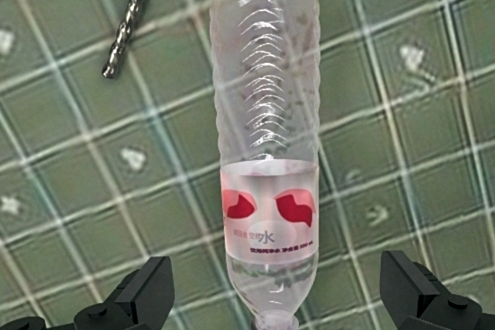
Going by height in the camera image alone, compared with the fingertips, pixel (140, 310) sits lower.
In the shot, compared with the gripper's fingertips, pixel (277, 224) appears higher.
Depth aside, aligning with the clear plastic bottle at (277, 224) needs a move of 0.1 centimeters right and 0.4 centimeters up.
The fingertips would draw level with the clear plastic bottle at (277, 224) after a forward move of 4.7 centimeters.
